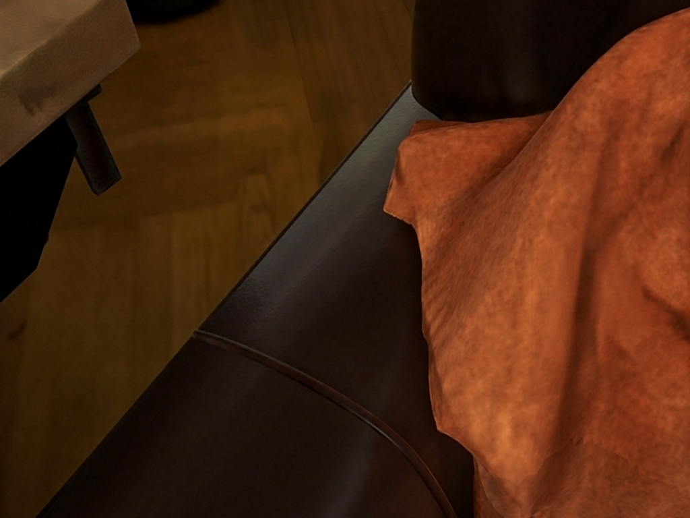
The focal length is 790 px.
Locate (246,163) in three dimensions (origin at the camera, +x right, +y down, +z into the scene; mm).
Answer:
(-160, -156, 1287)

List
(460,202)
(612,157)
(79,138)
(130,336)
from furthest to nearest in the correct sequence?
(130,336), (79,138), (460,202), (612,157)

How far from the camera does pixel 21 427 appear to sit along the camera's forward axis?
3.302 feet

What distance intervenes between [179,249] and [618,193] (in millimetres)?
996

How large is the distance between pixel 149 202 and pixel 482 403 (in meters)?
1.08

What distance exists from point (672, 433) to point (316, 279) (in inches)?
5.58

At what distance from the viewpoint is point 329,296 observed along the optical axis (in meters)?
0.31

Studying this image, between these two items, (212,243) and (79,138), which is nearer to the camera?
(79,138)

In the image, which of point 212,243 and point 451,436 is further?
point 212,243

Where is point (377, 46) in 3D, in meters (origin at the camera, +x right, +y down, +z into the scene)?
(0.059, -0.394, 1.460)

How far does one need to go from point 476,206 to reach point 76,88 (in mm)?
161

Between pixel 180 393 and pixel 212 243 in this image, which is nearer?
pixel 180 393

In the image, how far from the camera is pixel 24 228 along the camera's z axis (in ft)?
1.05

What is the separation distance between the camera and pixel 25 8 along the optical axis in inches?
11.74

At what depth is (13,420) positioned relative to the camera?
1014 millimetres

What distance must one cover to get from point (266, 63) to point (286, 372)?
1245mm

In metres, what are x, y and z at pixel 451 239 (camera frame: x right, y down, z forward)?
(0.038, -0.007, 0.284)

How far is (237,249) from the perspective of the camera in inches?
45.98

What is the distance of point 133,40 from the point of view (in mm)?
321

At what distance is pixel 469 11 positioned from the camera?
33.2 cm

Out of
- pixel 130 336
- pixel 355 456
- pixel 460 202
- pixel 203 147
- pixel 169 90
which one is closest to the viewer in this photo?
pixel 355 456

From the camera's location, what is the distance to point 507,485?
23.0cm

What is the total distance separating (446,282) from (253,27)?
4.429ft
